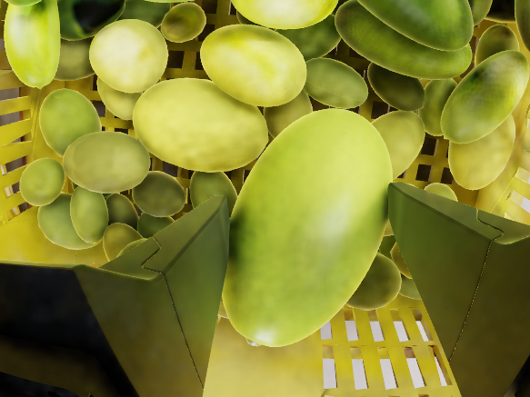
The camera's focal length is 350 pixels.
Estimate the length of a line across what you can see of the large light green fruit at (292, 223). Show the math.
Real span ≈ 4.6 cm
Opposite edges: (238, 196), (371, 262)
Span in the image = √((371 - 238)² + (262 - 196)²) = 148 px
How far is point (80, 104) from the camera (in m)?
0.19
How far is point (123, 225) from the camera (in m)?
0.21
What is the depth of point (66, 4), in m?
0.16
